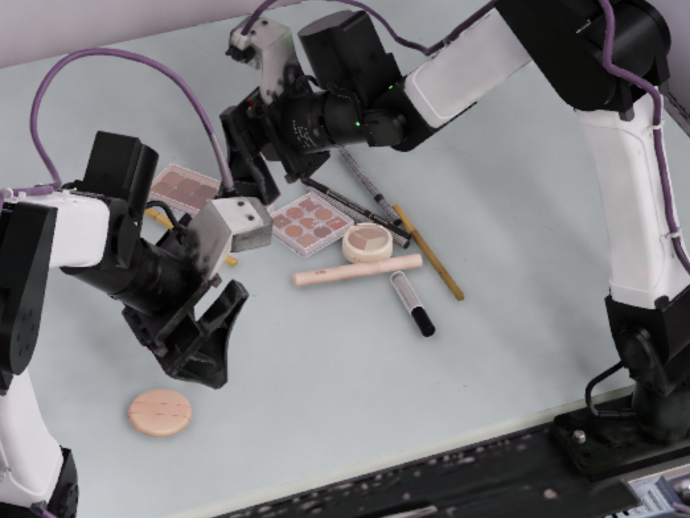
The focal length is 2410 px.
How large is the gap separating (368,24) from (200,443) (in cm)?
41.5

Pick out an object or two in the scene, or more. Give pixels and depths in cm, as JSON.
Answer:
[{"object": "round pink powder puff", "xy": [148, 414], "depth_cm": 220.8}, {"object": "small square palette", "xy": [311, 226], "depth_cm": 241.9}, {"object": "pink tube", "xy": [358, 267], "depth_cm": 237.1}]

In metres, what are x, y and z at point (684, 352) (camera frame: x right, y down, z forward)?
(0.303, 0.083, 2.162)

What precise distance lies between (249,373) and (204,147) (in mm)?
354

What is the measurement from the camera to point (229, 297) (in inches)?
81.78

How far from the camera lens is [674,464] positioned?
7.190ft

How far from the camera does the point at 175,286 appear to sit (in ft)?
6.808

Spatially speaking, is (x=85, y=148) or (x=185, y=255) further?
(x=85, y=148)

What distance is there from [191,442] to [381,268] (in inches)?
11.70

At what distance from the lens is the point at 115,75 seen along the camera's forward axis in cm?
262.9

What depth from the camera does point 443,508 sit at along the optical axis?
7.022 feet

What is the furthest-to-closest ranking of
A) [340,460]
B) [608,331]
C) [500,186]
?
[500,186], [608,331], [340,460]

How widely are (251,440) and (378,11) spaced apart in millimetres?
711

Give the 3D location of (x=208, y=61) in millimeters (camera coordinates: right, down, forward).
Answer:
(-151, -218, 2654)

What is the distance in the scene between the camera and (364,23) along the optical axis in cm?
222.1

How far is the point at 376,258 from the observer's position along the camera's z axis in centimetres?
238.3

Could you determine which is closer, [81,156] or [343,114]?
[343,114]

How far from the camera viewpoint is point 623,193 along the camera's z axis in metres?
2.061
